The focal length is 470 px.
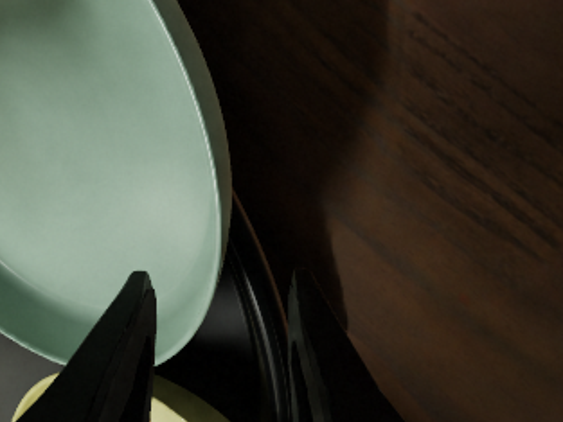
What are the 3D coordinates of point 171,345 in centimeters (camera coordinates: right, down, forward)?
(-3.5, 4.3, 15.1)

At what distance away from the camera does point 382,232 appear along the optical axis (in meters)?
0.157

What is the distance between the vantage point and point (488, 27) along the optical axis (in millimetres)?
129

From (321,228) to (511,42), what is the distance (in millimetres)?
77

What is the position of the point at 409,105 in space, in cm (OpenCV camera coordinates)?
(3.7, -3.1, 14.1)

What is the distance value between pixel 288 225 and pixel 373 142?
4.1 centimetres

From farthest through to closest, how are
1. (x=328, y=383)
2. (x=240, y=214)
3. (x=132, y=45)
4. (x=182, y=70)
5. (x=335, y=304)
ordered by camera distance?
(x=335, y=304) > (x=240, y=214) > (x=132, y=45) > (x=182, y=70) > (x=328, y=383)

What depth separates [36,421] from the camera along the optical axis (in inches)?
2.37

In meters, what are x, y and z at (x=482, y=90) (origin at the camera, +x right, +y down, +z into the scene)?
(0.055, -0.033, 0.135)

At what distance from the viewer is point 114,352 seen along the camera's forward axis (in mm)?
73

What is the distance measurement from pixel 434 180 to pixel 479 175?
12mm

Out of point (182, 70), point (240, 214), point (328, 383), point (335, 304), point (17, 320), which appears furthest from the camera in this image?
point (17, 320)

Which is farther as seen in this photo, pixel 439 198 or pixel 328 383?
pixel 439 198

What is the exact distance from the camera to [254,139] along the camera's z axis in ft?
0.519

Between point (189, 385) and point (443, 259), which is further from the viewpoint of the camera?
point (189, 385)

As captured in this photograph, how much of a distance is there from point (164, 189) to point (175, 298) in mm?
43

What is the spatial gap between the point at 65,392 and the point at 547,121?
0.431 ft

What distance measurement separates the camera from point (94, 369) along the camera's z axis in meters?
0.069

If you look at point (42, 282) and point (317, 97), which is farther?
point (42, 282)

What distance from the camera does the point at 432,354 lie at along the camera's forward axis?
16.7cm

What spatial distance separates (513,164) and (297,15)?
0.247ft

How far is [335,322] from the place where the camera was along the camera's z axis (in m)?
0.082

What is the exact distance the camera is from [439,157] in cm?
14.4
